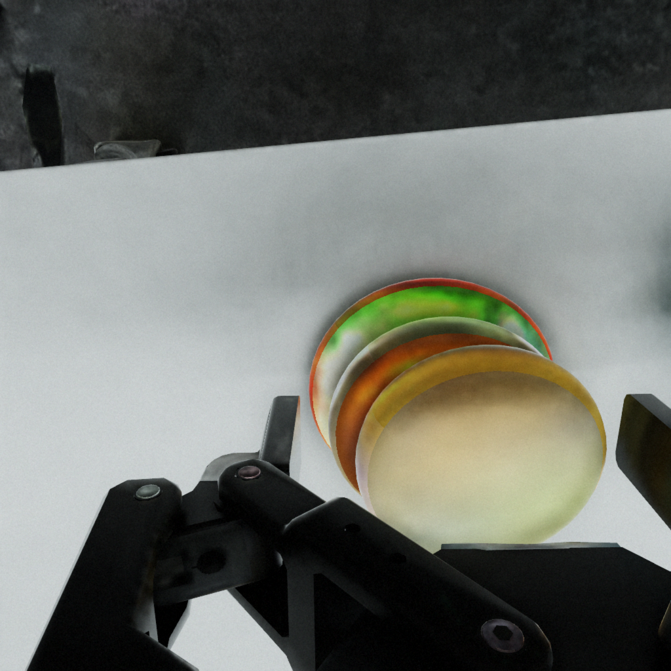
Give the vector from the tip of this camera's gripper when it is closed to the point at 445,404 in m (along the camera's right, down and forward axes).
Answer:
(-0.008, -0.004, -0.031)

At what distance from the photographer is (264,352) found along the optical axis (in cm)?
18.3

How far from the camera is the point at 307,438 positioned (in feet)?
0.64

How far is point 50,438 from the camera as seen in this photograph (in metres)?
0.19

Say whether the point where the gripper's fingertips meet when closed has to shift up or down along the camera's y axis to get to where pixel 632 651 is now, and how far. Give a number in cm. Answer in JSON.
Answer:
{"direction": "down", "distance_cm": 2.0}

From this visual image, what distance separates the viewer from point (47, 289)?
0.17 m

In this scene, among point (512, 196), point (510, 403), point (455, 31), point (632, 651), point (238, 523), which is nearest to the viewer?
point (632, 651)

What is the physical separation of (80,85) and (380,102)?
447 mm

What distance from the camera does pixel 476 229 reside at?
0.17m

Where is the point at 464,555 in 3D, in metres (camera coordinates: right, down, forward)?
(0.021, 0.036, 0.097)

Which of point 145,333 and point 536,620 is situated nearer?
point 536,620

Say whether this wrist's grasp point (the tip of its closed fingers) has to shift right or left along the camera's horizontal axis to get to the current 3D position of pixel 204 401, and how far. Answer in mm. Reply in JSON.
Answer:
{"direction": "left", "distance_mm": 76}

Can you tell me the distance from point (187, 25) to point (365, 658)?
941 mm

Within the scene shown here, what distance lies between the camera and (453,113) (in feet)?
2.95

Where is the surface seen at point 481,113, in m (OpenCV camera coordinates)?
(0.221, -0.336, 0.899)

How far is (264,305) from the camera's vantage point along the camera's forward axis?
17.8cm

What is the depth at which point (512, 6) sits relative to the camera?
84.7 centimetres

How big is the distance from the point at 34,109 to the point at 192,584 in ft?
3.18

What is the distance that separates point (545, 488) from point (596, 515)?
72 millimetres

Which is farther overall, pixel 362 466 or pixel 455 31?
pixel 455 31

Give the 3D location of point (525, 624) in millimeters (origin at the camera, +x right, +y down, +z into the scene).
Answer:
(23, 35, 73)

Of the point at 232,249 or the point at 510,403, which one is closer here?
the point at 510,403

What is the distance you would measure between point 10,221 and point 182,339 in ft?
0.19

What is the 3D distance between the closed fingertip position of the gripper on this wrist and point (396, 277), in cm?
4.1

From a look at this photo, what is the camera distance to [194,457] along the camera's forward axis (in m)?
0.20

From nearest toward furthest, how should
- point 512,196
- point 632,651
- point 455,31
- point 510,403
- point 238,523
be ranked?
1. point 632,651
2. point 238,523
3. point 510,403
4. point 512,196
5. point 455,31

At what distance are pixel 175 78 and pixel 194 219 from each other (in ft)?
2.67
